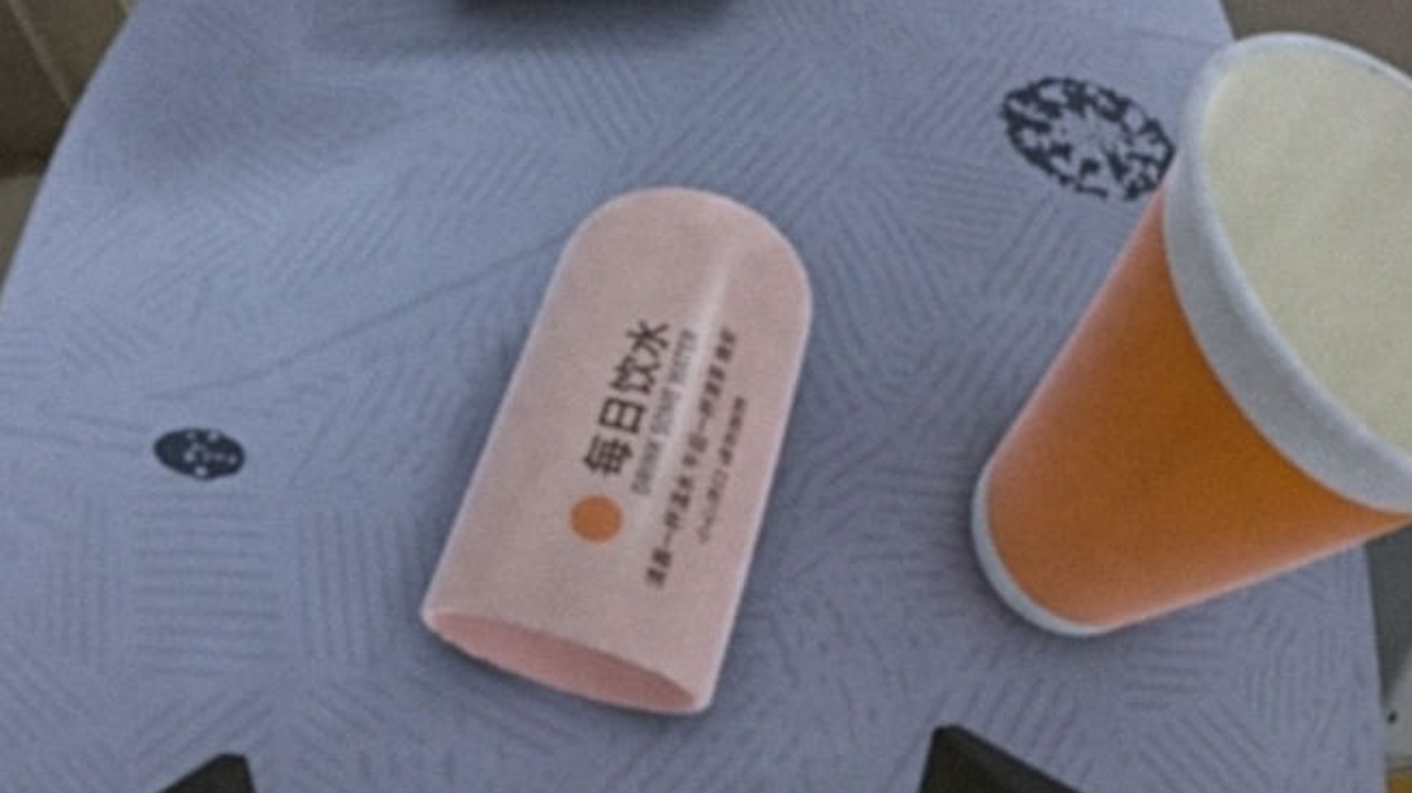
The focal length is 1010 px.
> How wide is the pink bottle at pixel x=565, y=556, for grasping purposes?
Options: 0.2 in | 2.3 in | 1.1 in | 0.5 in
2.3 in
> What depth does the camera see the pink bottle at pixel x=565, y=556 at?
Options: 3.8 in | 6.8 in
6.8 in
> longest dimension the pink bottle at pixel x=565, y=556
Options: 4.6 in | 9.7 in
4.6 in
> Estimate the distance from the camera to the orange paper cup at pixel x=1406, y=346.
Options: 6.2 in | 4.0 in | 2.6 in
6.2 in
